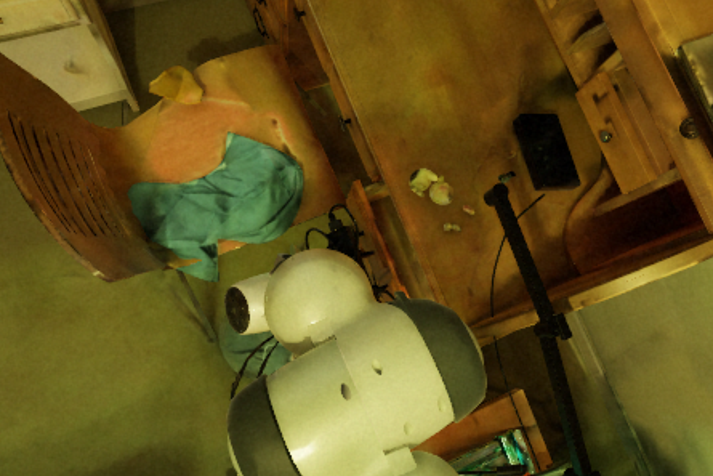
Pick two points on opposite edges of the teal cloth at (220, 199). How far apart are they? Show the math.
Actual size: about 34.2 cm
Edge pixels: (160, 244), (284, 153)
Size in the image = sqrt((284 - 160)^2 + (244 - 153)^2) = 154 px
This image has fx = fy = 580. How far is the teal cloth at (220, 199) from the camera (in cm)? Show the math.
Distance = focal length * actual size / size in the image = 580 * 34.2 / 154 = 128.8 cm
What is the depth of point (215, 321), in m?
1.683
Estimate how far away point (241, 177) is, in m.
1.341
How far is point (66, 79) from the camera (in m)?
1.596
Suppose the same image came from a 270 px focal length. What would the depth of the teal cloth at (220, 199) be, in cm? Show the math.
Distance = focal length * actual size / size in the image = 270 * 34.2 / 154 = 60.0 cm
